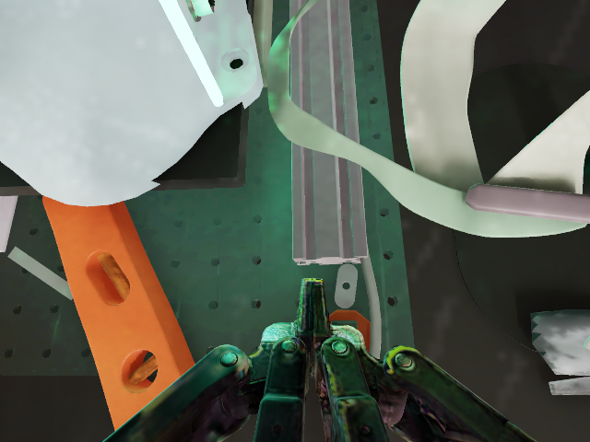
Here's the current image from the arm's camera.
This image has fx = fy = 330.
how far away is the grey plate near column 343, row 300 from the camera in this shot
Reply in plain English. The grey plate near column 343, row 300 sits 0.181m from the camera.
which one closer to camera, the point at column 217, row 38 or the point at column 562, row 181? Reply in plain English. Weighing the point at column 217, row 38 against the point at column 562, row 181 for camera distance, the nearer is the point at column 562, row 181.
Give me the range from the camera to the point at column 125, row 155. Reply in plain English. The camera depth at the point at column 125, row 155 is 0.162m.
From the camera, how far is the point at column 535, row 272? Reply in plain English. The photo places the point at column 535, row 272 at a depth of 0.185m.
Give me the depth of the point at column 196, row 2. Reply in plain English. The camera's distance to the point at column 196, row 2 comes out to 0.164m.
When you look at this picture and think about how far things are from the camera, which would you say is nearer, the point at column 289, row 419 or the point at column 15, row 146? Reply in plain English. In this photo, of the point at column 289, row 419 and the point at column 15, row 146, the one closer to the camera is the point at column 289, row 419.
